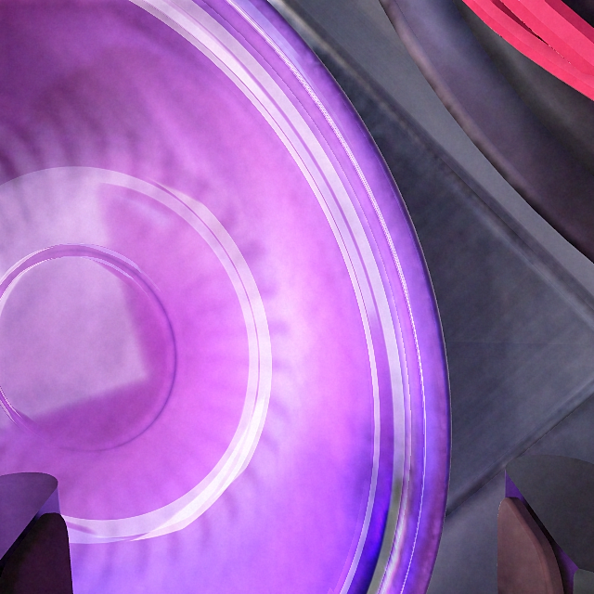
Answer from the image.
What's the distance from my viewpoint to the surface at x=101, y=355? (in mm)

299 mm

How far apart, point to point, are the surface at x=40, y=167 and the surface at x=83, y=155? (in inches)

1 in

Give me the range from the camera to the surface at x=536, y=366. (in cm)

27 cm

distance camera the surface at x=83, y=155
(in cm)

29 cm

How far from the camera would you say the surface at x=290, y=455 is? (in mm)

260 mm

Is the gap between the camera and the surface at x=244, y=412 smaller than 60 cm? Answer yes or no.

yes

